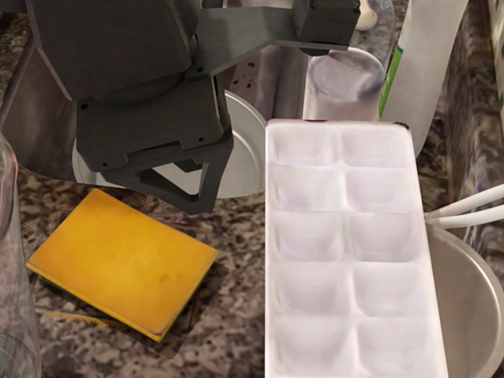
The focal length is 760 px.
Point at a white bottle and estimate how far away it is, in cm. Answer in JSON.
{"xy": [415, 93], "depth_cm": 57.5}
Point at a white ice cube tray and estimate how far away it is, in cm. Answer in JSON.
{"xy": [343, 303], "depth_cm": 42.1}
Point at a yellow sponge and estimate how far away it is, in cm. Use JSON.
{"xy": [153, 289], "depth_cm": 54.0}
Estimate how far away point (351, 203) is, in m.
0.473
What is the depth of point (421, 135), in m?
0.614
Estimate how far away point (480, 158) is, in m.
0.549
